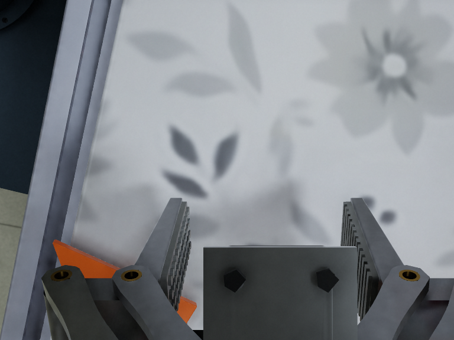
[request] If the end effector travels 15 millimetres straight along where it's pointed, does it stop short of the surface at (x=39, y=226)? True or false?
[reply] true
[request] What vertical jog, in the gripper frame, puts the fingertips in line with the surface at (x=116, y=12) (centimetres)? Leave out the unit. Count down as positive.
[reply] -7.6
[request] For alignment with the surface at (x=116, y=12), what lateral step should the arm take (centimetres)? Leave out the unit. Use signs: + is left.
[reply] 6.7
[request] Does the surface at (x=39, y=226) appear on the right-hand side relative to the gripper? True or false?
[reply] false
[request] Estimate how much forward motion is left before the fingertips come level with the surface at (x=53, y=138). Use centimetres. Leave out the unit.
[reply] 4.3
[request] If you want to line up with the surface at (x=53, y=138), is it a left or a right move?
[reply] left
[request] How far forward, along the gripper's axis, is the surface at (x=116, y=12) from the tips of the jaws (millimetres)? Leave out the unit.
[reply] 59
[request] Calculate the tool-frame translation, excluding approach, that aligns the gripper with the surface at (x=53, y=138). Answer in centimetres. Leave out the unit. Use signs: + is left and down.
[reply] [9.8, -2.1]
